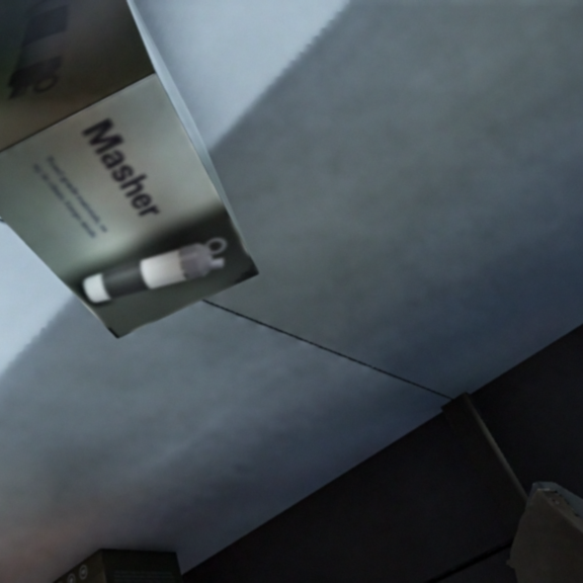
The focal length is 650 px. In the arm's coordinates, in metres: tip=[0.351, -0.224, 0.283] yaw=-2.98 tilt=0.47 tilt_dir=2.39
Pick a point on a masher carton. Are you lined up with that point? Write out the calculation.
Masher carton: at (147, 233)
Spot straight below the gripper: above the picture
Error right in the picture ~ 0.011 m
Error up in the picture ~ -0.081 m
Picture right, in the arm's axes = (cos(yaw), sin(yaw)) = (cos(-2.98), sin(-2.98)) = (-0.987, -0.161)
Picture up, in the arm's axes = (-sin(yaw), cos(yaw)) = (0.161, -0.987)
Move = error right * picture right + error up * picture up = 0.011 * (-0.987, -0.161) + (-0.081) * (0.161, -0.987) = (-0.024, 0.078) m
Target = tip + move = (0.351, -0.224) + (-0.024, 0.078) = (0.327, -0.146) m
Distance to move = sqrt((-0.024)**2 + 0.078**2) = 0.082 m
Lined up (within 0.02 m)? 0.082 >= 0.02, so no
